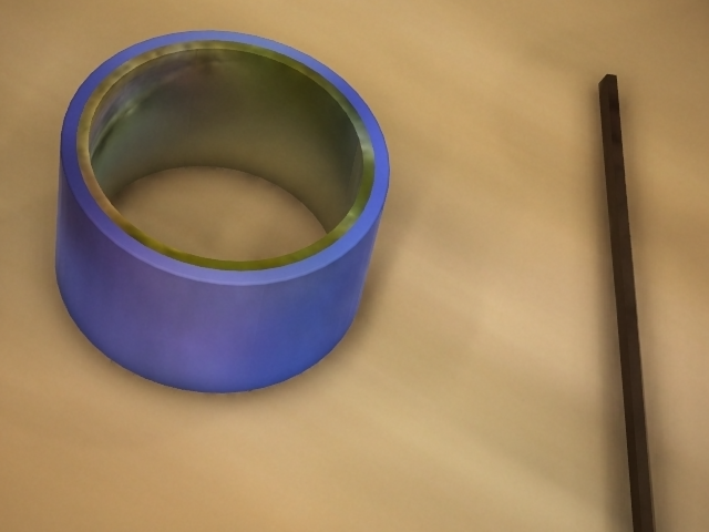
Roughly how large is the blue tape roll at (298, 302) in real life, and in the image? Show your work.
True span ≈ 9.6 cm
Edges: (211, 392), (232, 32)
Apparent span = √((232 - 211)² + (392 - 32)²) = 361 px
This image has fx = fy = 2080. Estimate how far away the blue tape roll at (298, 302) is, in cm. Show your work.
Distance = focal length · true span / apparent span = 2080 · 9.6 / 361 = 55.3 cm
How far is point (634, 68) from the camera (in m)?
0.643
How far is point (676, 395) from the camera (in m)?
0.570
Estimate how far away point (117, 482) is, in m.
0.529
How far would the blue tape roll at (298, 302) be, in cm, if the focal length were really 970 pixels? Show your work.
Distance = focal length · true span / apparent span = 970 · 9.6 / 361 = 25.8 cm
